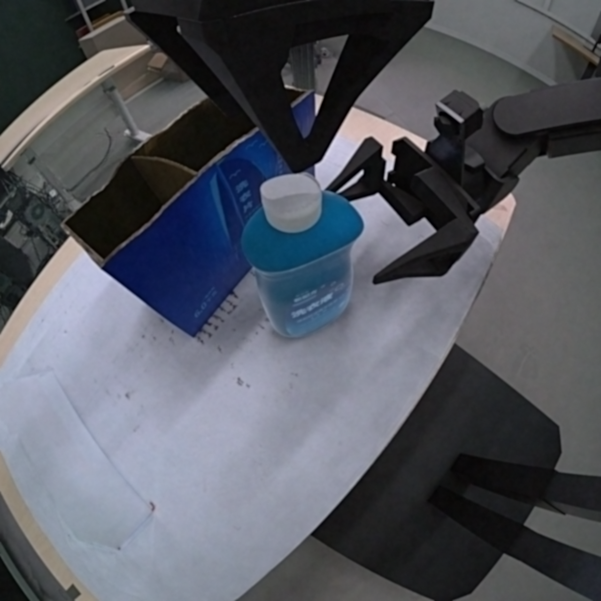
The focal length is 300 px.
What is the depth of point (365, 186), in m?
0.272
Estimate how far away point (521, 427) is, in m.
0.596
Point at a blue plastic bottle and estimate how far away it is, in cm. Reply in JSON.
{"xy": [294, 274], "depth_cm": 18.4}
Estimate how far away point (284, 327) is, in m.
0.273
